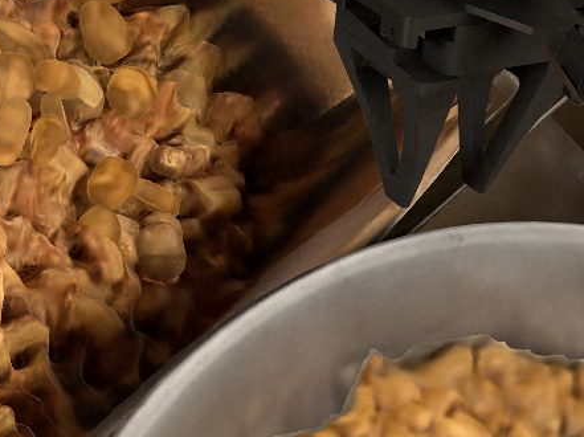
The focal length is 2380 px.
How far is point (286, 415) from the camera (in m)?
1.041
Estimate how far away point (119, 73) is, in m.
1.200
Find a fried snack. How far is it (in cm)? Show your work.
Pixel: (176, 159)
Endpoints: (155, 156), (191, 168)
Size in the image = √((191 − 155)² + (168 − 156)²) = 38 px
Real size ≈ 2.0 cm
Depth = focal length × real size / size in the image = 2380 × 2.0 / 38 = 125.3 cm
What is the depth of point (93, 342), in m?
1.108
